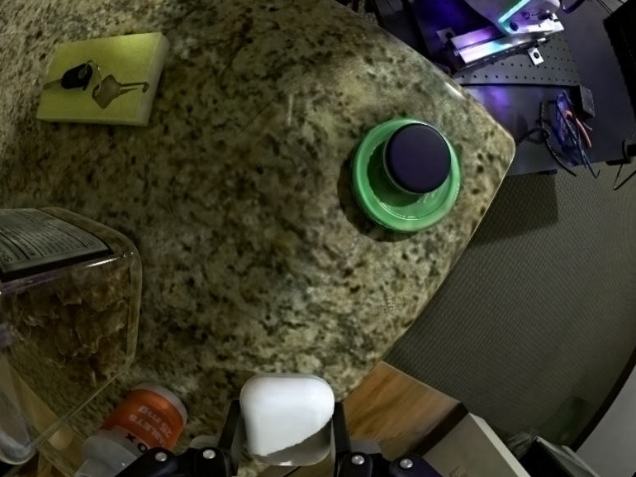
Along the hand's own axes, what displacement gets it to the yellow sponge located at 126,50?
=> left: 11.9 centimetres, up: 21.9 centimetres, forward: 4.1 centimetres
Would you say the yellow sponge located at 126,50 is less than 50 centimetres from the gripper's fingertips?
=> yes
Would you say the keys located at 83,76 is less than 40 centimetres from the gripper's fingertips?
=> yes
